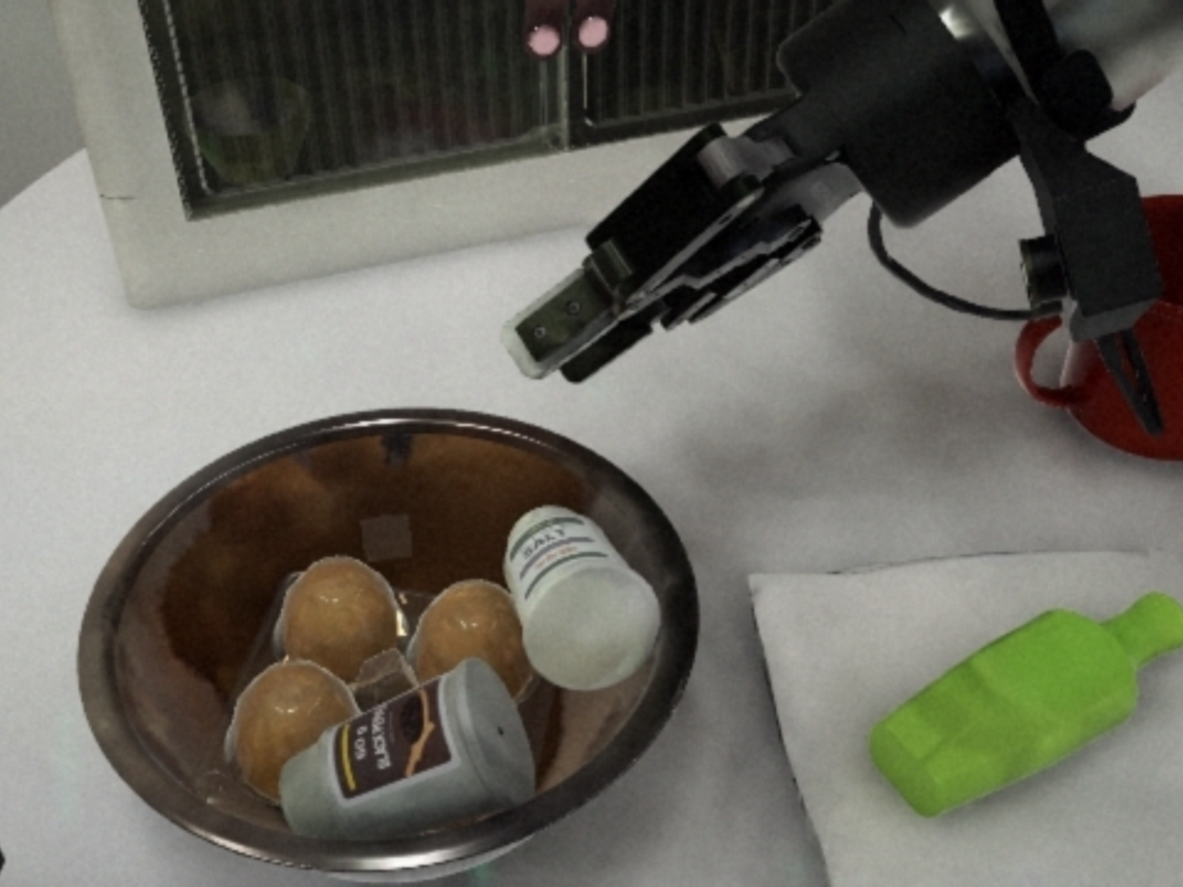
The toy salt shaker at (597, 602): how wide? approx. 42mm
